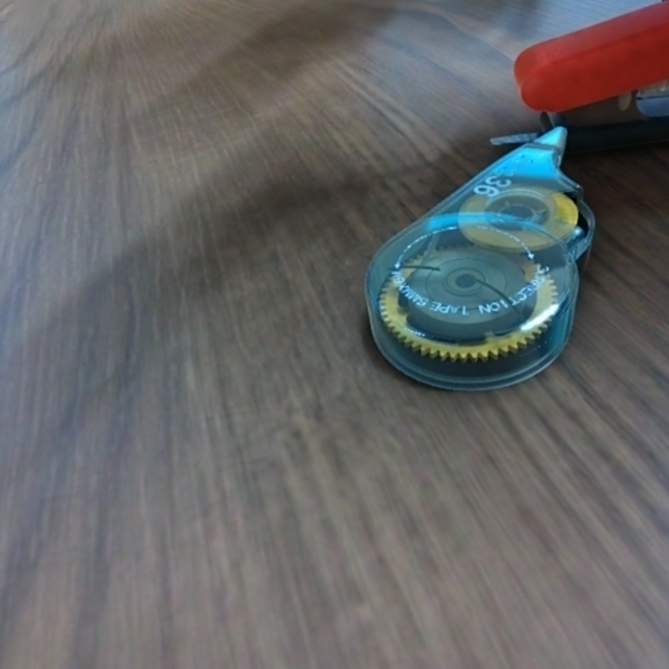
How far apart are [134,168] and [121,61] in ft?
0.550

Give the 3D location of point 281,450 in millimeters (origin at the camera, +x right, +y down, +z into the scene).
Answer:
(-11, 25, 119)

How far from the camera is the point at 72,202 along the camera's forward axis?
0.729ft

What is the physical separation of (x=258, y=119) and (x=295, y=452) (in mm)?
181

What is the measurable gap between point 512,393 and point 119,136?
0.746ft

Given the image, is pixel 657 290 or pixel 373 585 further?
pixel 657 290

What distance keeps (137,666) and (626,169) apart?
7.09 inches

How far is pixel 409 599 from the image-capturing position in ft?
0.306

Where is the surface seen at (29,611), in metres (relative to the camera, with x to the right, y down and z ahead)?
(-0.056, 0.051, 0.103)

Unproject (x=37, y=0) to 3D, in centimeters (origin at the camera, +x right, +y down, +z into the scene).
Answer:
(-30.4, -34.2, 57.3)

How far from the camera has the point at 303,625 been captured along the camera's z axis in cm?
9.3

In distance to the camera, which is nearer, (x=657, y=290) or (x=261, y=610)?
(x=261, y=610)

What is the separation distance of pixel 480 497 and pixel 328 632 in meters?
0.036

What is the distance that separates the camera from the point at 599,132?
17.7 cm

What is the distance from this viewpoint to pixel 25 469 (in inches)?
5.03

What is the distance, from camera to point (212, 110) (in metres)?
0.268

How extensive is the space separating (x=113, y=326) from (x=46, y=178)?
0.123 m

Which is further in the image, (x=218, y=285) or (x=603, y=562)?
(x=218, y=285)

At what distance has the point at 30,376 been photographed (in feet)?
0.494

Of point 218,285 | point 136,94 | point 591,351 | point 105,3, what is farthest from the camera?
point 105,3

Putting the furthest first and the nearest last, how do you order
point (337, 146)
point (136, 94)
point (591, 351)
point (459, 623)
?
1. point (136, 94)
2. point (337, 146)
3. point (591, 351)
4. point (459, 623)

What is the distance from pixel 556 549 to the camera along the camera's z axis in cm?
9.5

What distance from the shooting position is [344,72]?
0.273 meters
